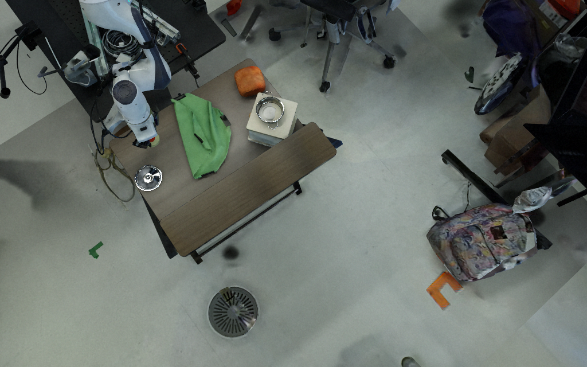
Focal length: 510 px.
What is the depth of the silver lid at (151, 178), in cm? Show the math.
Physical size ≈ 9.9 cm
Edges: (134, 178), (162, 178)
Size in pixels = 162 − 134 = 28 px
Depth = focal length × physical size ÷ size in pixels = 510 × 9.9 ÷ 28 = 180.3 cm
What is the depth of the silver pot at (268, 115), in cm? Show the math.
Physical size ≈ 10.0 cm
Edges: (260, 119), (280, 100)
Size in pixels = √((280 − 260)² + (119 − 100)²) = 28 px
Depth = focal length × physical size ÷ size in pixels = 510 × 10.0 ÷ 28 = 182.1 cm
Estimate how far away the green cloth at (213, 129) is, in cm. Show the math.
Physical size ≈ 18.9 cm
Edges: (181, 138), (231, 124)
Size in pixels = √((231 − 181)² + (138 − 124)²) = 52 px
Depth = focal length × physical size ÷ size in pixels = 510 × 18.9 ÷ 52 = 185.4 cm
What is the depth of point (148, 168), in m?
1.833
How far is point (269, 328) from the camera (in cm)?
237.3
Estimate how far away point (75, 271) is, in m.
2.401
